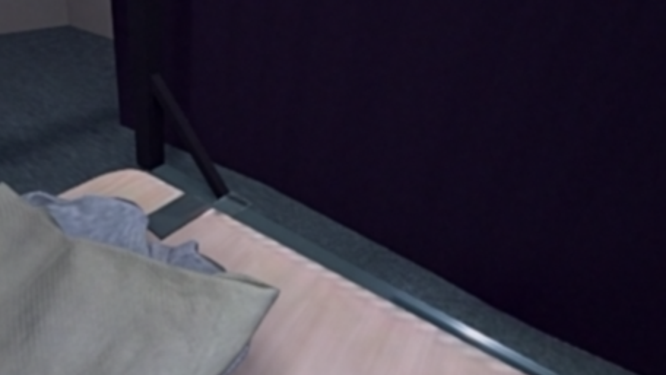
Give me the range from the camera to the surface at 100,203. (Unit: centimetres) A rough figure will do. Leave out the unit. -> 19
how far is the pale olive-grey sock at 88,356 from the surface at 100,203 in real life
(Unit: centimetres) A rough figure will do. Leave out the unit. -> 9
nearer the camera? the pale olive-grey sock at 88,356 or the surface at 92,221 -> pale olive-grey sock at 88,356
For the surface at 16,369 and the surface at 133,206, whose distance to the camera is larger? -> surface at 133,206
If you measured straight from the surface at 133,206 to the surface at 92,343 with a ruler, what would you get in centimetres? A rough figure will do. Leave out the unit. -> 8
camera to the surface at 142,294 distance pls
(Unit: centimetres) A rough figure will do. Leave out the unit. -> 14
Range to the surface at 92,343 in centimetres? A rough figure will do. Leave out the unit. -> 12
